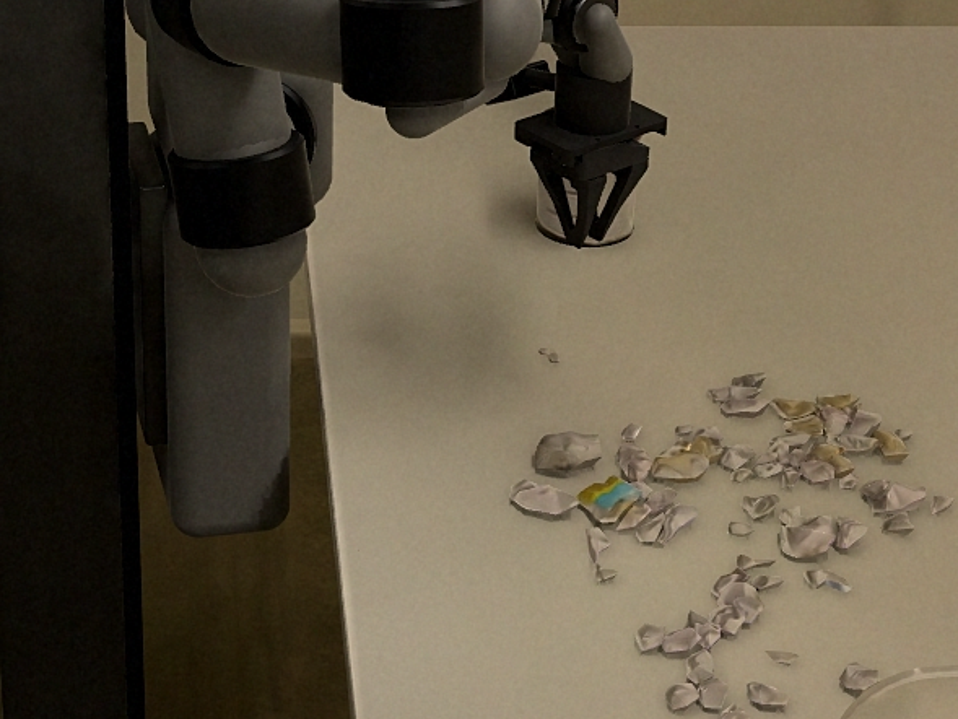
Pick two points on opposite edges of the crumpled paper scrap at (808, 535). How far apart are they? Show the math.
Actual span ≈ 3.9 cm
Edge pixels: (780, 535), (835, 535)
Apparent span = 835 − 780 = 55 px
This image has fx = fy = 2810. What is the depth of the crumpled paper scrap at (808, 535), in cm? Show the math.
Depth = focal length × actual span ÷ apparent span = 2810 × 3.9 ÷ 55 = 199.3 cm
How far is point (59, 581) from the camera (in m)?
2.201
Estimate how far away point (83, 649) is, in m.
2.238
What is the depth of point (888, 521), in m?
2.027
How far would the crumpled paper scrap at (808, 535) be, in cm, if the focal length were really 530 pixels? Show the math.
Depth = focal length × actual span ÷ apparent span = 530 × 3.9 ÷ 55 = 37.6 cm
